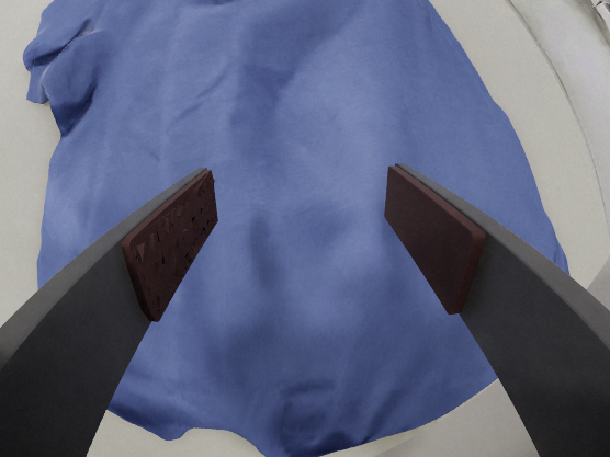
Compared with the fingertips, the point at [68, 95] sits off to the side by 17.3 centimeters left.
To line up with the point at [61, 224], the gripper must shift left.
Aligning the TCP with the point at [123, 50] requires a shift to the left.
The approach depth from the fingertips to the point at [61, 224] is about 4.0 centimeters.
